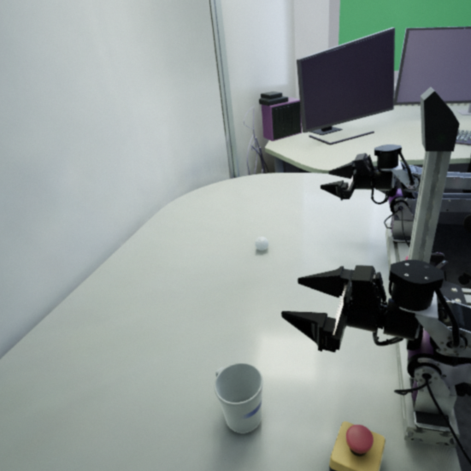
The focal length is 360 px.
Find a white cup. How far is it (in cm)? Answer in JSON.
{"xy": [236, 378], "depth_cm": 66.0}
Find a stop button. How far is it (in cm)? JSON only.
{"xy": [347, 454], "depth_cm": 54.4}
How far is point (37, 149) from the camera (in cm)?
89.4
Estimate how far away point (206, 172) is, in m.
1.664
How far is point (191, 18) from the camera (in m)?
1.357
